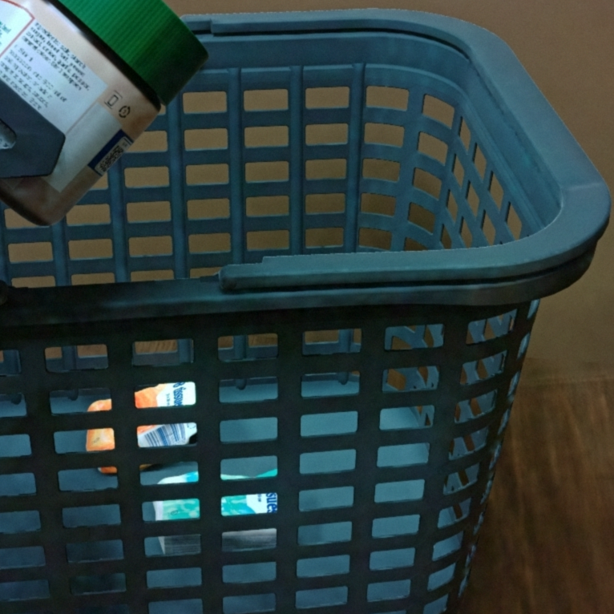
| Euclidean the spot at pixel (14, 321)–the grey plastic basket near (306, 421) | 0.373 m |
| deeper object, the spot at pixel (576, 372) vs the spot at pixel (490, 203) | The spot at pixel (576, 372) |
| the grey plastic basket near (306, 421) camera distance | 0.894 m |
